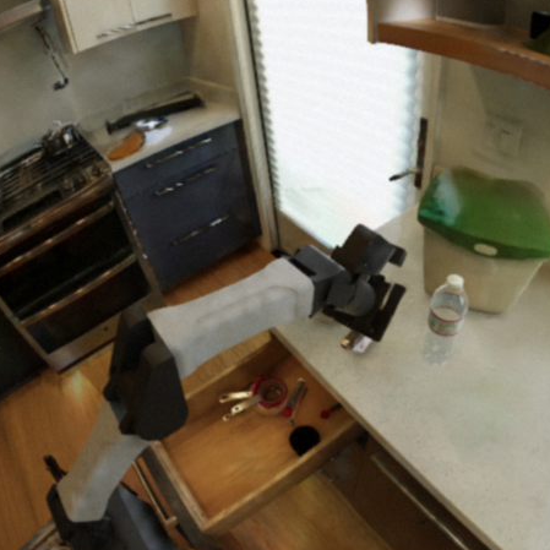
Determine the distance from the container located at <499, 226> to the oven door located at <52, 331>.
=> 187 cm
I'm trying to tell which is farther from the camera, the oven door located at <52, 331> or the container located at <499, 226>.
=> The oven door
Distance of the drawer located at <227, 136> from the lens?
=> 183 cm
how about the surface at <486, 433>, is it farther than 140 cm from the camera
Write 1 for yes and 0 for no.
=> 0
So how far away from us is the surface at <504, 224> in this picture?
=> 60 cm
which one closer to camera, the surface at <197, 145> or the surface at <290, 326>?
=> The surface at <290, 326>
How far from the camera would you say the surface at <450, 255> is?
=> 67 cm
